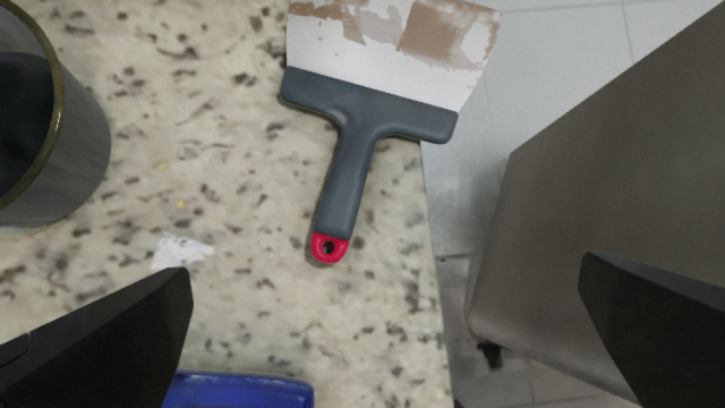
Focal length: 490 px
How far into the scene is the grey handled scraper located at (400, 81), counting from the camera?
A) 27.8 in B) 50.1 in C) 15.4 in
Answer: C
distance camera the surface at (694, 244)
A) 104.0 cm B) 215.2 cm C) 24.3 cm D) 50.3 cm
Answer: D
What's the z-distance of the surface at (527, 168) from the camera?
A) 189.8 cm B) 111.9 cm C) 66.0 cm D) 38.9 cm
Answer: B
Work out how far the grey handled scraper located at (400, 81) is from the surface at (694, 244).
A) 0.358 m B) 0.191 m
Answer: A
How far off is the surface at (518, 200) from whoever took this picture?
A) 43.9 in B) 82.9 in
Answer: A
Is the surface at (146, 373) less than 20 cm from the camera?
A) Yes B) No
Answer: A
